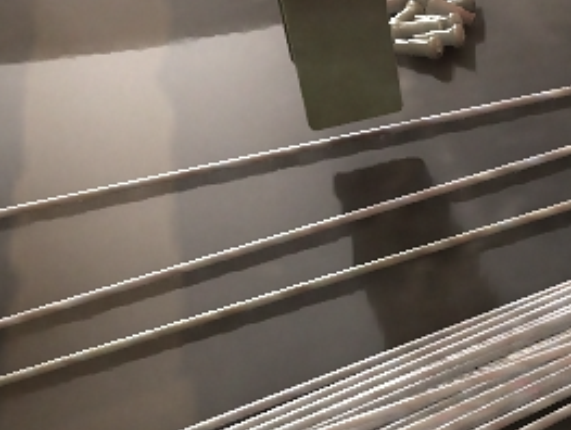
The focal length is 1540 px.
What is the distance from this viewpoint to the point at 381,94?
14.35 inches

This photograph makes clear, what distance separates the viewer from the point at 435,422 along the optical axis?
29.6cm

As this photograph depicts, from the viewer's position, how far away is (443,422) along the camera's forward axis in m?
0.298

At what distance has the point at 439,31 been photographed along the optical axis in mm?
419

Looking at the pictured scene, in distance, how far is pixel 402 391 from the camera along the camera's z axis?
30.6cm

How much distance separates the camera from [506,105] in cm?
38.9

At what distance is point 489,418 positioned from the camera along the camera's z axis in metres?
0.299

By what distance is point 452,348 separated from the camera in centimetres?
31.4
